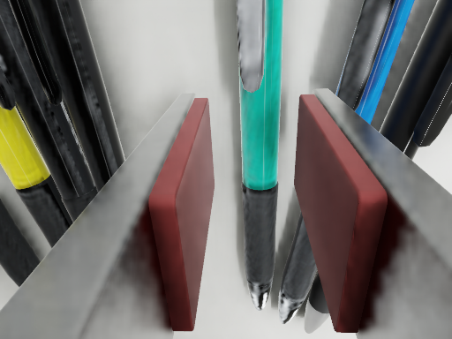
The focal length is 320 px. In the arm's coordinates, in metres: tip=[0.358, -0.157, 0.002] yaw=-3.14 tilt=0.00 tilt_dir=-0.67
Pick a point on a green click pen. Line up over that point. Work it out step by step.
Green click pen: at (266, 101)
Spot straight below the gripper: (253, 132)
Gap right in the image ≈ 0.003 m
Gap up in the image ≈ 0.009 m
Image right, in the arm's axes = (cos(yaw), sin(yaw)) = (cos(-3.14), sin(-3.14)) = (-1.000, -0.002)
Image up, in the arm's axes = (-sin(yaw), cos(yaw)) = (0.002, -1.000)
Move = gap right · image right + gap up · image up = 0.003 · (-1.000, -0.002) + 0.009 · (0.002, -1.000) = (-0.003, -0.009) m
Goal = tip + move = (0.358, -0.157) + (-0.003, -0.009) = (0.355, -0.166) m
Length of the move = √((-0.003)² + (-0.009)²) = 0.009 m
Lined up to begin with (within 0.02 m)? 0.009 < 0.02, so yes
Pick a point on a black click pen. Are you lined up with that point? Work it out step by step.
Black click pen: at (71, 21)
Spot straight below the gripper: (253, 132)
Gap right in the image ≈ -0.041 m
Gap up in the image ≈ 0.028 m
Image right, in the arm's axes = (cos(yaw), sin(yaw)) = (cos(-3.14), sin(-3.14)) = (-1.000, -0.002)
Image up, in the arm's axes = (-sin(yaw), cos(yaw)) = (0.002, -1.000)
Move = gap right · image right + gap up · image up = -0.041 · (-1.000, -0.002) + 0.028 · (0.002, -1.000) = (0.041, -0.028) m
Goal = tip + move = (0.358, -0.157) + (0.041, -0.028) = (0.399, -0.185) m
Length of the move = √(0.041² + (-0.028)²) = 0.050 m
Lined up (within 0.02 m)? 0.050 ≥ 0.02, so no
